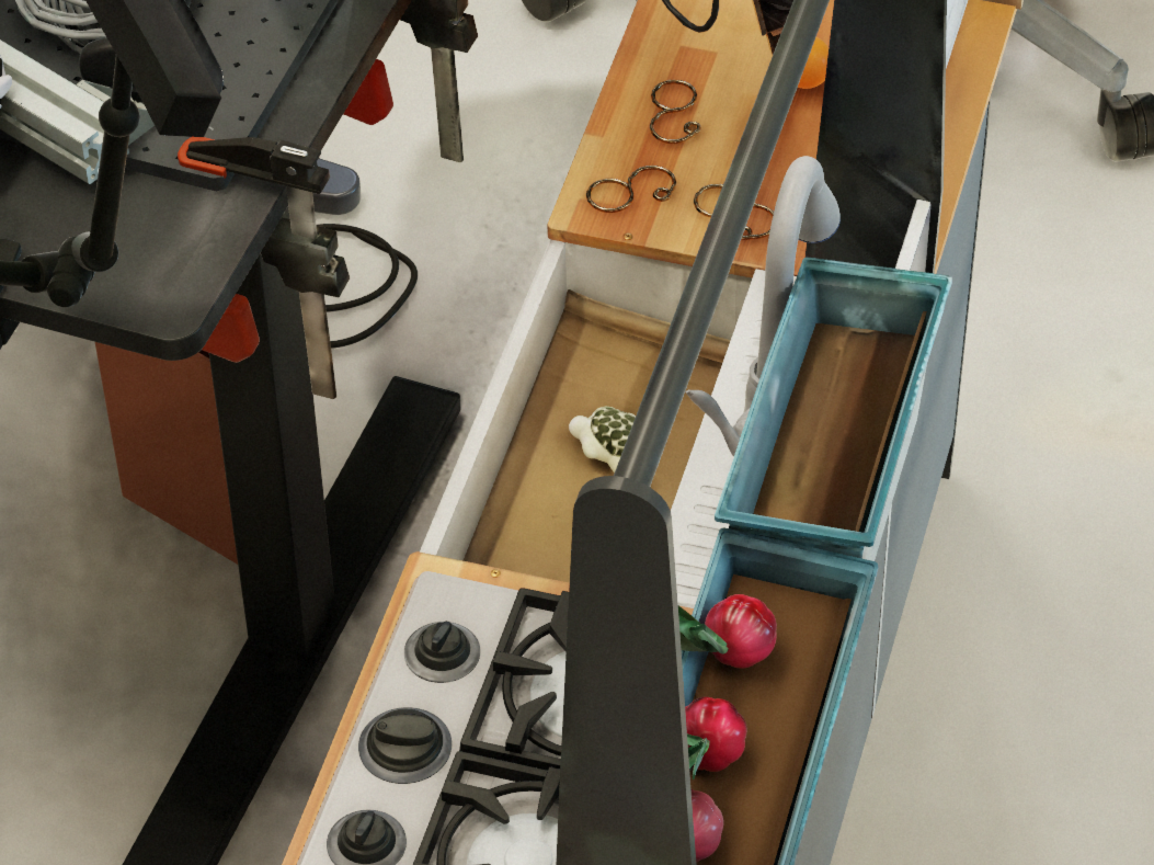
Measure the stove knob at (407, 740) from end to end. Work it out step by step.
Physical span ≈ 4.9 cm
Edges: (367, 740), (442, 740)
Apparent span = 442 − 367 = 75 px
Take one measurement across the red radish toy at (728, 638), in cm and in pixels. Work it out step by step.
Physical span ≈ 4.1 cm
Edges: (726, 598), (730, 665)
Apparent span = √((730 − 726)² + (665 − 598)²) = 67 px
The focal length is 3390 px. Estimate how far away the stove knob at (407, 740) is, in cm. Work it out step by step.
Depth = focal length × physical span / apparent span = 3390 × 4.9 / 75 = 221.5 cm
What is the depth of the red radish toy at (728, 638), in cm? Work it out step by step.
Depth = focal length × physical span / apparent span = 3390 × 4.1 / 67 = 207.4 cm
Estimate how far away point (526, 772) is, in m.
2.185
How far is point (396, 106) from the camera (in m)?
3.479
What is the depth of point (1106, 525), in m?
3.124
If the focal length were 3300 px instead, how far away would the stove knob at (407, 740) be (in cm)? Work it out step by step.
Depth = focal length × physical span / apparent span = 3300 × 4.9 / 75 = 215.6 cm
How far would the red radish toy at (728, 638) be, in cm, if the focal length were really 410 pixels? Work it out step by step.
Depth = focal length × physical span / apparent span = 410 × 4.1 / 67 = 25.1 cm
